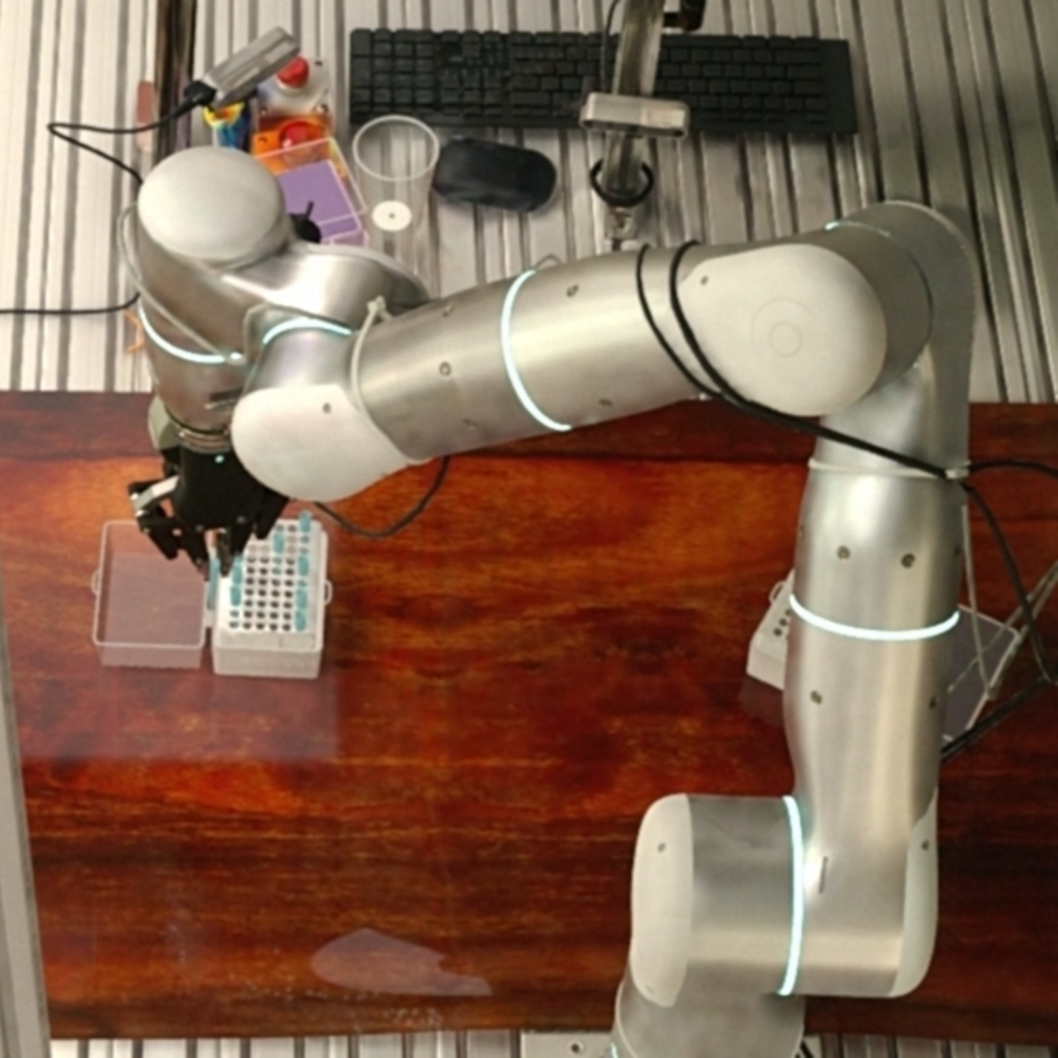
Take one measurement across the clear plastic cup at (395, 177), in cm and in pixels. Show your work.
True span ≈ 11.1 cm
Edges: (395, 115), (395, 240)
Span in pixels = 240 − 115 = 125 px
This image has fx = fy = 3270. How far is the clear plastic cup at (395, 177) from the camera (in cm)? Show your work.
Distance from the camera = focal length × true span / span in pixels = 3270 × 11.1 / 125 = 290.4 cm
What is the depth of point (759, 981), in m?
2.043
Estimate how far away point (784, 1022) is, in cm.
214.6
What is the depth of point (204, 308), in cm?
219.7
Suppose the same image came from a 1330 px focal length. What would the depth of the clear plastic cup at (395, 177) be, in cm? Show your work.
Distance from the camera = focal length × true span / span in pixels = 1330 × 11.1 / 125 = 118.1 cm
